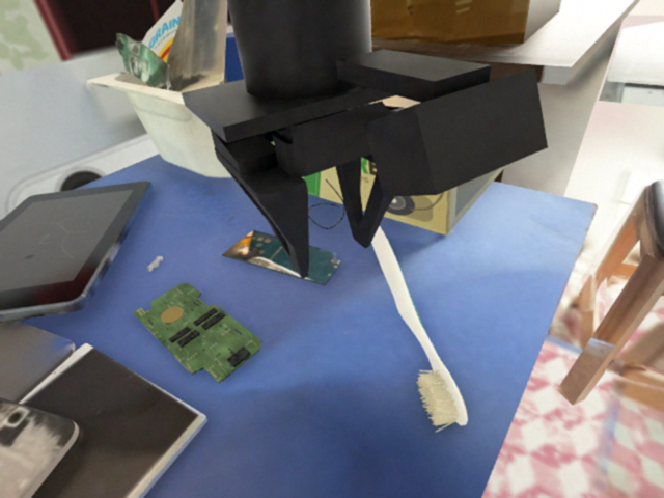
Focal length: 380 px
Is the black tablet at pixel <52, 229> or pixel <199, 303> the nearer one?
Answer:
pixel <199, 303>
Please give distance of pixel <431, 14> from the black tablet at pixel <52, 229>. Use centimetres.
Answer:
48.6
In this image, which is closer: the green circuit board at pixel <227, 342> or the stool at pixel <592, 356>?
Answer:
green circuit board
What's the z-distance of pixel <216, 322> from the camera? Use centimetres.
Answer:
25.3
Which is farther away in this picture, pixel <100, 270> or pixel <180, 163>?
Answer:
pixel <180, 163>
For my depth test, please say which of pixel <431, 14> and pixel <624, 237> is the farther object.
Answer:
pixel <624, 237>
